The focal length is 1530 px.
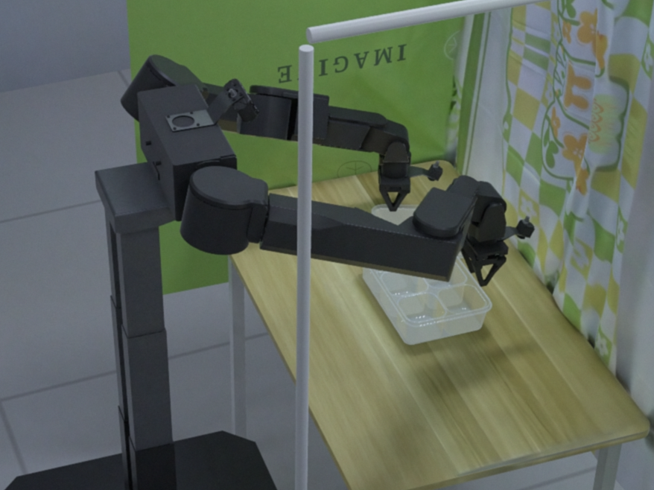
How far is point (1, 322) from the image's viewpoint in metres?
4.274

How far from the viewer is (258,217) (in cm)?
254.4

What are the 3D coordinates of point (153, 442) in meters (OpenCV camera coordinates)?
(-0.342, 0.389, 3.010)

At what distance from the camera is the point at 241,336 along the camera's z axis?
11.907 ft

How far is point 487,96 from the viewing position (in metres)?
3.393

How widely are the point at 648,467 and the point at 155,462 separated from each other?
3.169 feet

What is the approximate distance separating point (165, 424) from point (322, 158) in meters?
0.812

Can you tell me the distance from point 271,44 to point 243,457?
94.4cm

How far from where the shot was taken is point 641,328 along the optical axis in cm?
287.9

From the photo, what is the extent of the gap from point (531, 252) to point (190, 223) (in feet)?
3.274

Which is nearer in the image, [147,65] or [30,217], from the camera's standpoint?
[147,65]

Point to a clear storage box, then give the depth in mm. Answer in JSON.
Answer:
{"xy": [468, 319], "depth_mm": 3068}

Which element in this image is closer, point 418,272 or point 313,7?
point 418,272

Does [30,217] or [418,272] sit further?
[30,217]

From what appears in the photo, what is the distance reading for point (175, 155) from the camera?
2.613m

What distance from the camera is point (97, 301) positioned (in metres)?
4.359

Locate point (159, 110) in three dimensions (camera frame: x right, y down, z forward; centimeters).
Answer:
(-30.0, -24.0, 273.2)

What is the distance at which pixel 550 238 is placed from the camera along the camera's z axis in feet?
10.411
